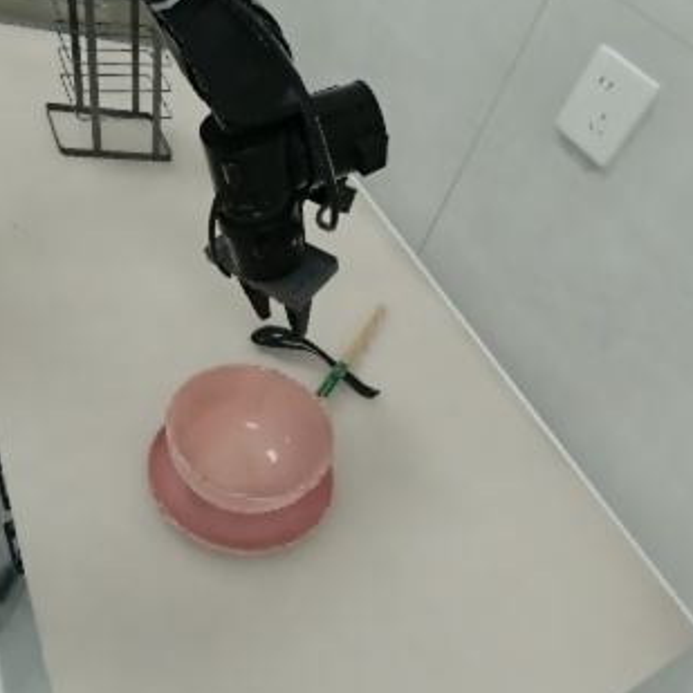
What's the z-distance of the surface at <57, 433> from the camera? Estimated at 52.0 cm.
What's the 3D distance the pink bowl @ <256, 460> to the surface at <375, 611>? Close to 17.6 cm.
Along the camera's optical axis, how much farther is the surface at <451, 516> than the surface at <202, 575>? The surface at <451, 516> is farther by 12.5 cm.
